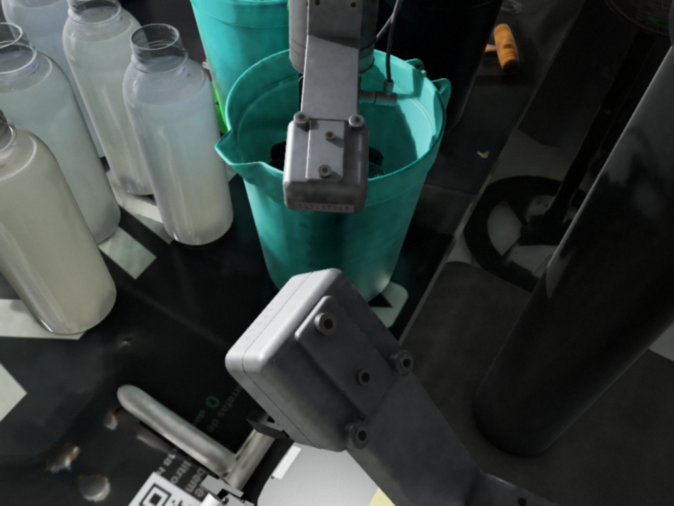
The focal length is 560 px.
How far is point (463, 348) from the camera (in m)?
0.923
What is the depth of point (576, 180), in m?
1.228
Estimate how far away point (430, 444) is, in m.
0.188
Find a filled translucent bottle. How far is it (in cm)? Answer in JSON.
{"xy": [194, 185], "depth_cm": 46.9}
